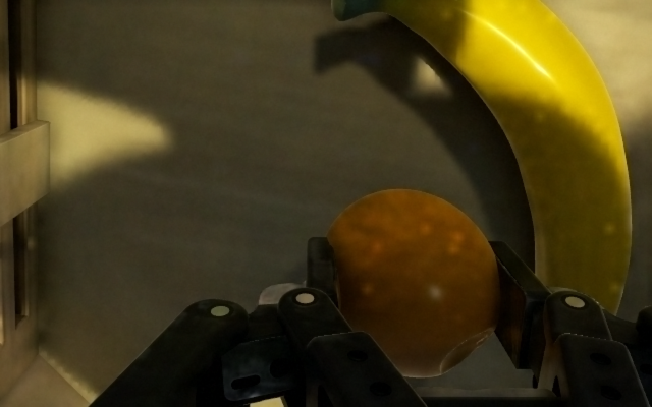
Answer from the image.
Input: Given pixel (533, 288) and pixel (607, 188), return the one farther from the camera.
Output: pixel (607, 188)
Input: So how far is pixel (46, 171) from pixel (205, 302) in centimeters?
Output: 13.7 cm
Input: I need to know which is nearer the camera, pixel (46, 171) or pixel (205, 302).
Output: pixel (205, 302)
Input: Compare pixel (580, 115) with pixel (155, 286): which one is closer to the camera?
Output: pixel (580, 115)
